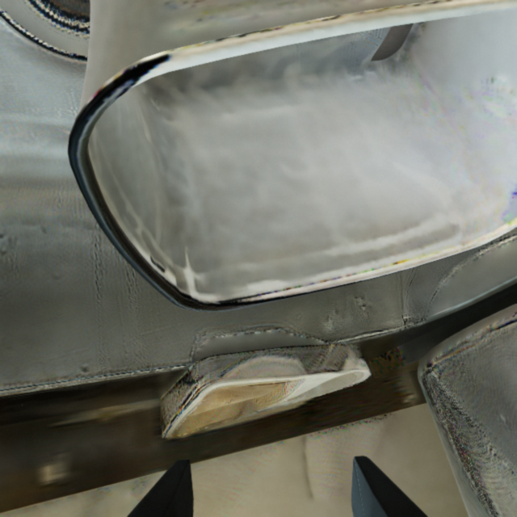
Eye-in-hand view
the point at <303, 247> vertical displacement from TCP boresight, wrist camera	Up by 18 millimeters
forward TCP travel left to the white soap holder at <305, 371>	187 millimeters
remaining fingertip advance to the point at <441, 288>	252 millimeters
the white soap holder offset left or right of the jaws	Right by 30 millimeters
the point at <252, 374> fingertip range	193 millimeters
